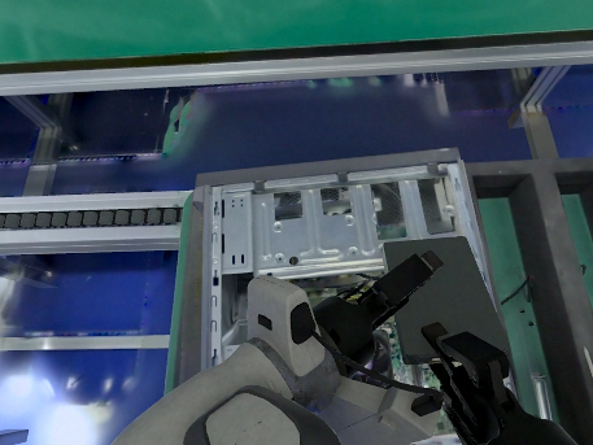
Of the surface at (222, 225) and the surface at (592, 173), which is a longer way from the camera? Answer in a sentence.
Comparing the surface at (222, 225) with the surface at (592, 173), the object at greater depth is the surface at (592, 173).
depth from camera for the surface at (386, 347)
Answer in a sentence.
The surface at (386, 347) has a depth from the camera of 51.2 cm.
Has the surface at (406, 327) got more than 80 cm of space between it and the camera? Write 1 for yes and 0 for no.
0
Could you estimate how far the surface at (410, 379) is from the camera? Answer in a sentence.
The surface at (410, 379) is at a depth of 55.1 cm.
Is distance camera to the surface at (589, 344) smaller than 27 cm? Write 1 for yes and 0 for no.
0
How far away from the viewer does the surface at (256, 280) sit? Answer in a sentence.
Seen from the camera, the surface at (256, 280) lies at a depth of 34.0 cm.
